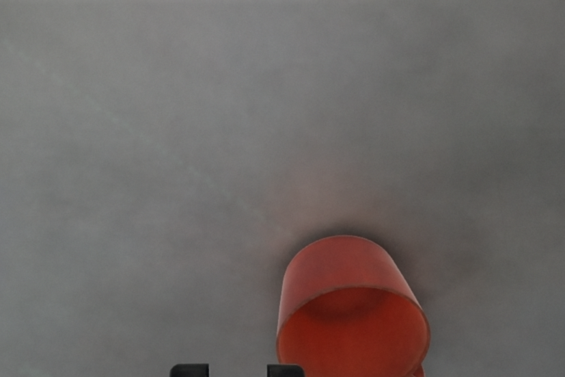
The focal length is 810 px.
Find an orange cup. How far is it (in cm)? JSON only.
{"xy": [351, 284], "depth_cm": 28.9}
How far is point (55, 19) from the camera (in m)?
0.277
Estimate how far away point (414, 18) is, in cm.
27.8
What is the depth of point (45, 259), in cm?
33.5
